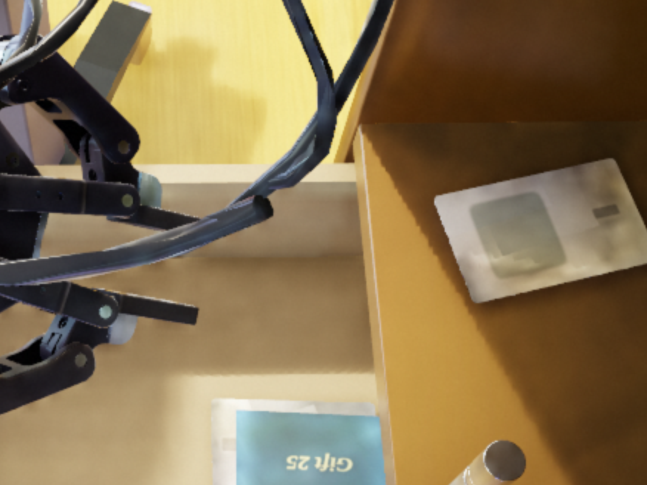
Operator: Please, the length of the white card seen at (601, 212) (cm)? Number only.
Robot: 8.7
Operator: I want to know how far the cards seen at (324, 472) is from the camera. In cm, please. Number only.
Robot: 61.4
